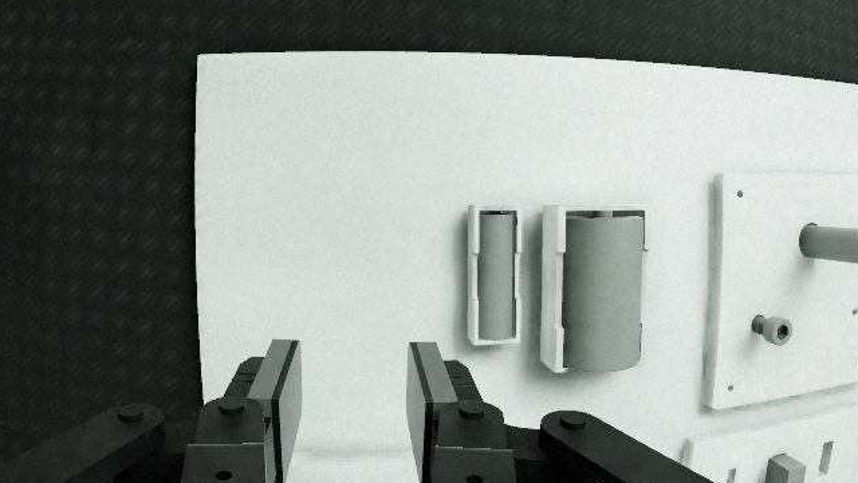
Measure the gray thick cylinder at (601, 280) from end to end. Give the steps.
Physical size ~ 6.2 cm
Edge pixels: (599, 371), (603, 210)
Size in pixels = sqrt((603 - 599)**2 + (371 - 210)**2) = 161 px
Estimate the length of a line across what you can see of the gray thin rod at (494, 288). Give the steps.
Physical size ~ 5.1 cm
Edge pixels: (494, 210), (494, 340)
Size in pixels = 340 - 210 = 130 px
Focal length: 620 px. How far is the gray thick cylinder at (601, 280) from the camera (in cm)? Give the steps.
Distance = focal length * physical size / size in pixels = 620 * 6.2 / 161 = 23.9 cm
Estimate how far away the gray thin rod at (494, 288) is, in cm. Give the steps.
Distance = focal length * physical size / size in pixels = 620 * 5.1 / 130 = 24.3 cm
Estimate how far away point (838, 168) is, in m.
0.262
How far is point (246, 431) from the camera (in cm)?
10.1
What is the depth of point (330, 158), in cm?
24.4
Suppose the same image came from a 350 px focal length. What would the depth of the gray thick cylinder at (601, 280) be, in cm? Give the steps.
Distance = focal length * physical size / size in pixels = 350 * 6.2 / 161 = 13.5 cm
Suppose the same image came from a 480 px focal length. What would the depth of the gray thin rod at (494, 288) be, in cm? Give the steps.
Distance = focal length * physical size / size in pixels = 480 * 5.1 / 130 = 18.8 cm
